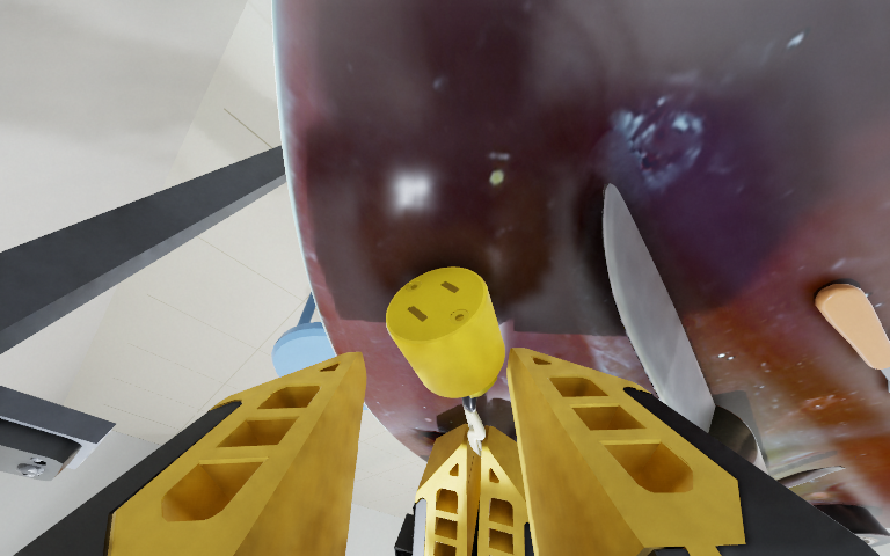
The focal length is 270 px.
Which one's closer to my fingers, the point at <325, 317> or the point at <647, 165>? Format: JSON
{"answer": "point at <325, 317>"}
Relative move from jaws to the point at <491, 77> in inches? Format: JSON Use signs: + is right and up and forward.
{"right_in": 1, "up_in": 3, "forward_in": 0}
